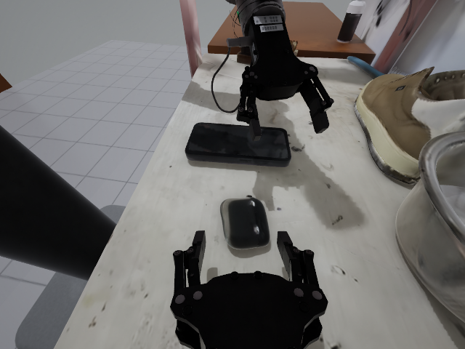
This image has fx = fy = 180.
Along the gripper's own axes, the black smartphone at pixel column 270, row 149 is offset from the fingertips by 5.2 cm right, 5.9 cm up and 13.0 cm forward.
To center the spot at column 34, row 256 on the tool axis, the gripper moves 31.4 cm left and 9.7 cm down.
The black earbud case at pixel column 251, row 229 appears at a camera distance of 19.6 cm.
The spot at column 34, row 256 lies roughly 33.8 cm from the fingertips.
